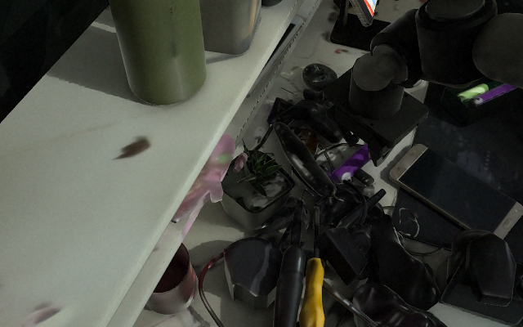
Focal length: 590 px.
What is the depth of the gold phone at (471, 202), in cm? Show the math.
True size ≈ 15.0 cm
Edges: (400, 159), (512, 228)
Size in the image = √((512 − 400)² + (228 − 159)²) = 132 px
Distance = focal length × true size ÷ size in the image = 590 × 15.0 ÷ 132 = 67.0 cm
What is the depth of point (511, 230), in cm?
68.1
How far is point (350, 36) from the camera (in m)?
0.876
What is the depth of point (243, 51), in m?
0.550
